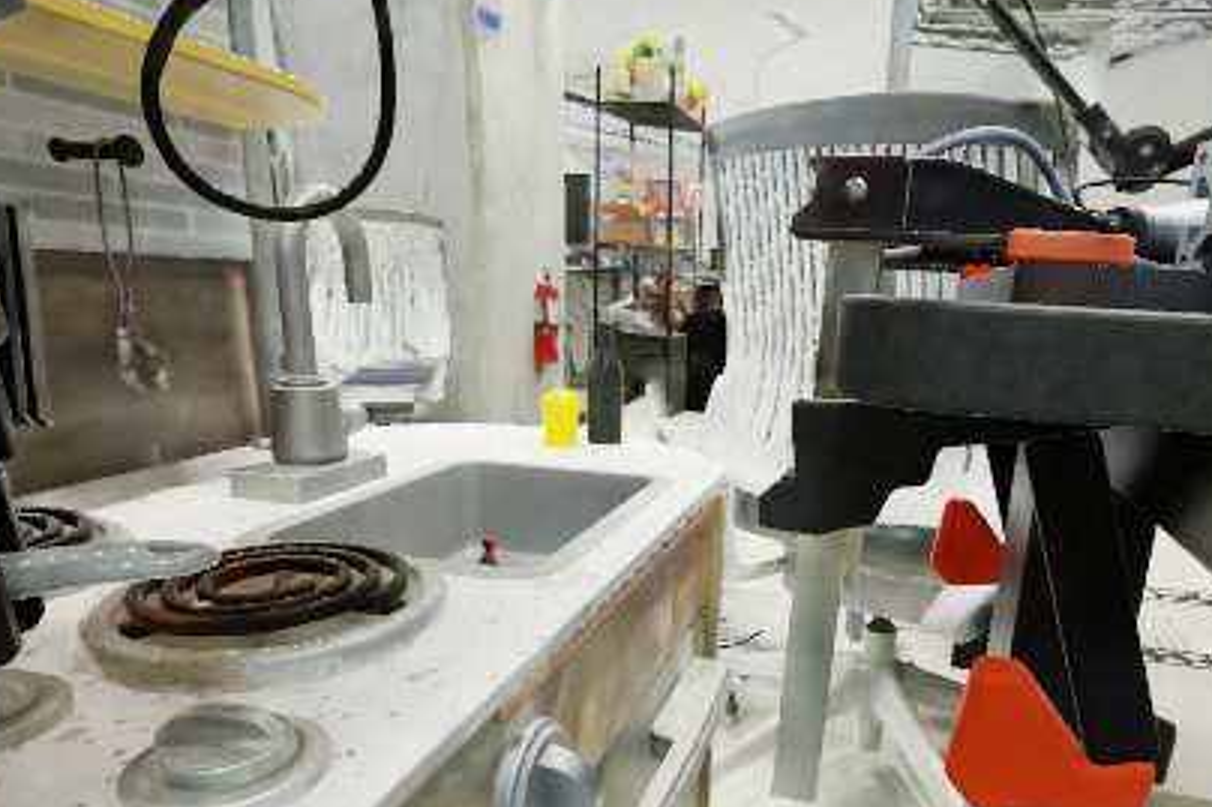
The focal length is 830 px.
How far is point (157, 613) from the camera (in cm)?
30.0
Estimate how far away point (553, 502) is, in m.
0.647
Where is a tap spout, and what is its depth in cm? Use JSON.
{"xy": [292, 271], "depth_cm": 51.4}
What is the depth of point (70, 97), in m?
0.484
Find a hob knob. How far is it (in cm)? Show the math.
Pixel: (208, 736)
Opposite edges: (225, 702), (225, 789)
Apparent size = 789 - 702 = 87 px
Physical size ≈ 2.4 cm
Depth = focal length × physical size / apparent size = 830 × 2.4 / 87 = 22.9 cm
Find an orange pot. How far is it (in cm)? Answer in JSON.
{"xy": [31, 574], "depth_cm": 17.8}
